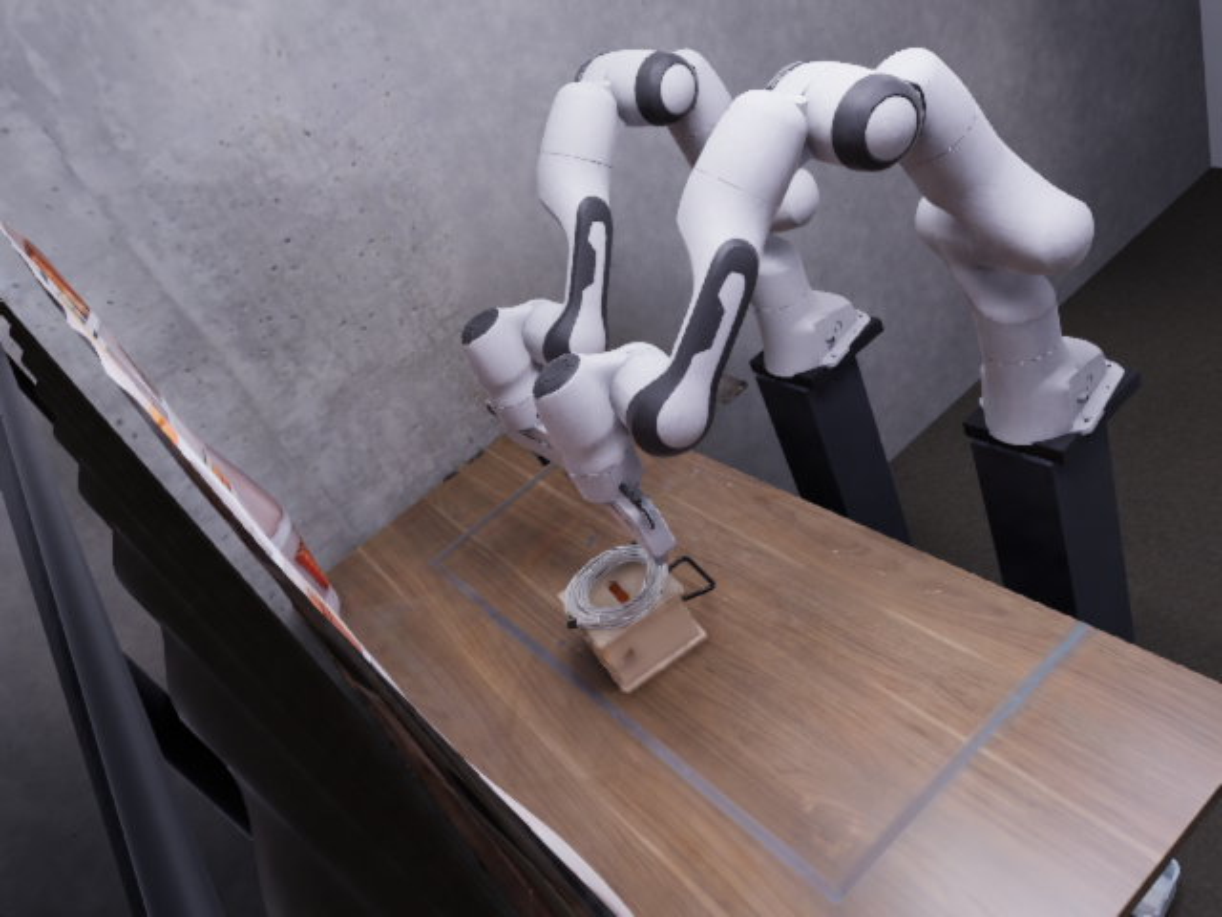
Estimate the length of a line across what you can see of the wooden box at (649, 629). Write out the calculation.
Real size ≈ 21.2 cm
Opposite edges: (602, 664), (714, 582)
Apparent size = √((714 - 602)² + (664 - 582)²) = 139 px
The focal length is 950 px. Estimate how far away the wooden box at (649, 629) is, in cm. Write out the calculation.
Distance from the camera = focal length × real size / apparent size = 950 × 21.2 / 139 = 144.9 cm
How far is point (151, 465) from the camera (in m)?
1.734
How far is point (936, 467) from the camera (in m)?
2.776
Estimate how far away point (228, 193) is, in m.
1.680
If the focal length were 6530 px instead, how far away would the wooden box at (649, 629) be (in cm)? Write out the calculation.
Distance from the camera = focal length × real size / apparent size = 6530 × 21.2 / 139 = 995.9 cm
